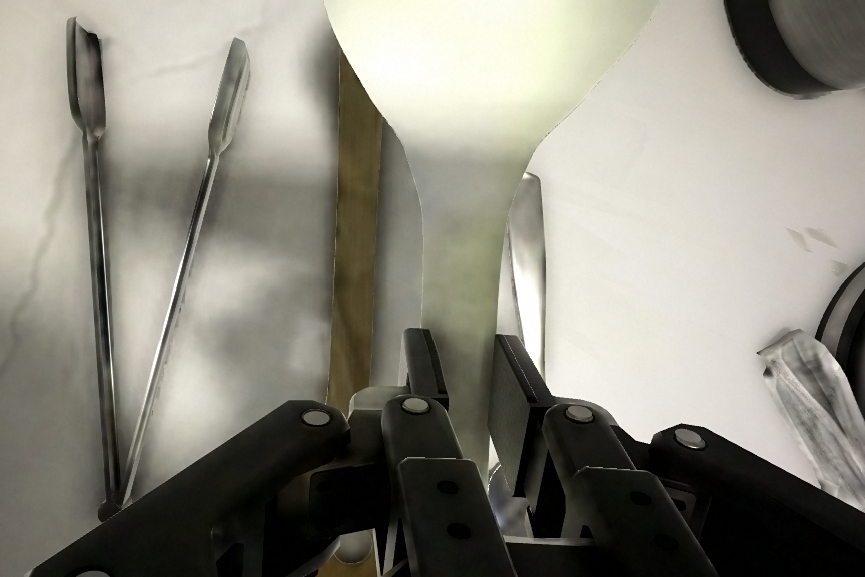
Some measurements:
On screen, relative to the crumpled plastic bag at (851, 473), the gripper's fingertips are higher.
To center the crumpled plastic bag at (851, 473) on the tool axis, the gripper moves 233 mm right and 138 mm down.
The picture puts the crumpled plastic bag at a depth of 360 mm.
